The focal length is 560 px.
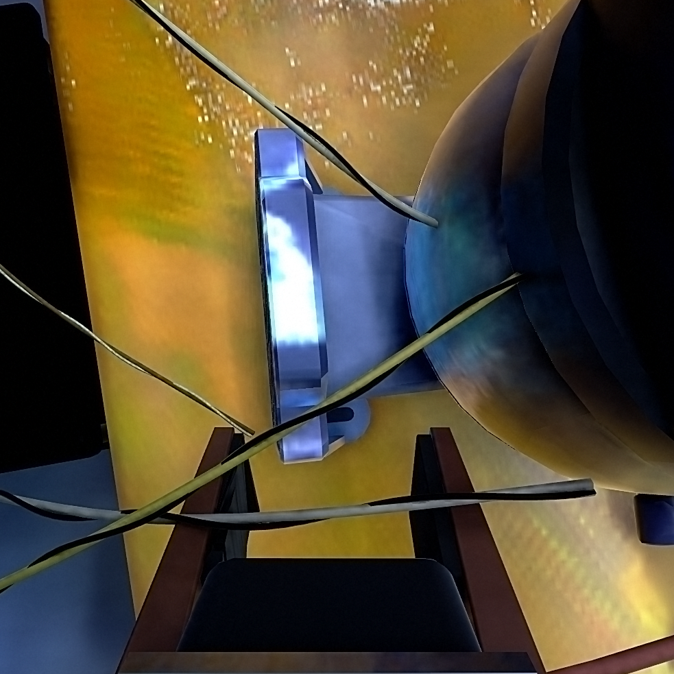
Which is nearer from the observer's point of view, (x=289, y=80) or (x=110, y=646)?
(x=289, y=80)

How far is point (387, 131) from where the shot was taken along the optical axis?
0.217 meters

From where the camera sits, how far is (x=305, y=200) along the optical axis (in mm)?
133

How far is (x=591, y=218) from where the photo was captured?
8.0cm

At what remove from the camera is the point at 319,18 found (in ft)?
0.719

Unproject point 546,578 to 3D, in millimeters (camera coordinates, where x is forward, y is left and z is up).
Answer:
(206, -77, -89)

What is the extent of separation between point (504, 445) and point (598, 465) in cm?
9.9

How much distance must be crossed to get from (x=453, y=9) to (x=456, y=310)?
0.185 meters

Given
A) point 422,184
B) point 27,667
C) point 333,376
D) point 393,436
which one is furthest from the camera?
point 27,667

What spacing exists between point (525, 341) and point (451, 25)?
17.2cm

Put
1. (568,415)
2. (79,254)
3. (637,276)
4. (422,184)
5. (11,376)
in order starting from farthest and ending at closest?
(79,254) > (11,376) > (422,184) > (568,415) > (637,276)

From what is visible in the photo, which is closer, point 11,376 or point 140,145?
point 140,145

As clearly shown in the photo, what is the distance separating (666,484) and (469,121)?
0.082 metres

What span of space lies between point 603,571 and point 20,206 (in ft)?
1.917

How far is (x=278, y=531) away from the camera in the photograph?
20.4 cm

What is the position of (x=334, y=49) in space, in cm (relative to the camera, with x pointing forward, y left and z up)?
(21.8, 0.1, 11.2)

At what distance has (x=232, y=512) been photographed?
10.4 cm

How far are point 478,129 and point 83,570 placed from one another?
3.250 ft

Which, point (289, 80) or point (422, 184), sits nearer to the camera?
point (422, 184)

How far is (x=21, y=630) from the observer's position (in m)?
0.886

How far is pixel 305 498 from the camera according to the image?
8.07 inches

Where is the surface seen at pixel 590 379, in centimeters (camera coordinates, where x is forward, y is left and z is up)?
(8.5, -3.9, -0.6)

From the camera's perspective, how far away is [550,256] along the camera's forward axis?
82 mm
